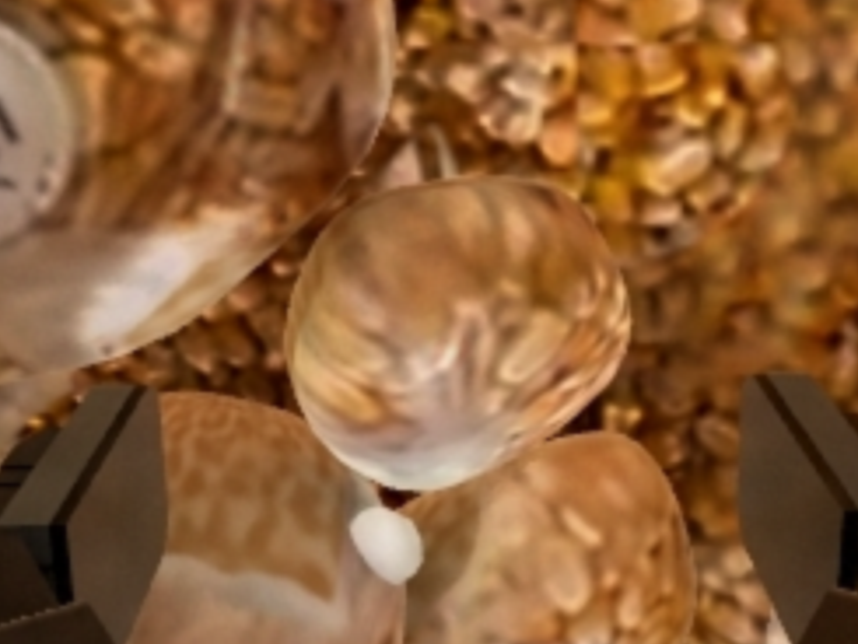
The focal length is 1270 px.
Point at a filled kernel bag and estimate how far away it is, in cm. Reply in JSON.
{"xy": [485, 327], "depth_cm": 18.5}
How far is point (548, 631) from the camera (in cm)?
20.2
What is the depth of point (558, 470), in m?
0.217
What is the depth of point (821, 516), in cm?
12.1
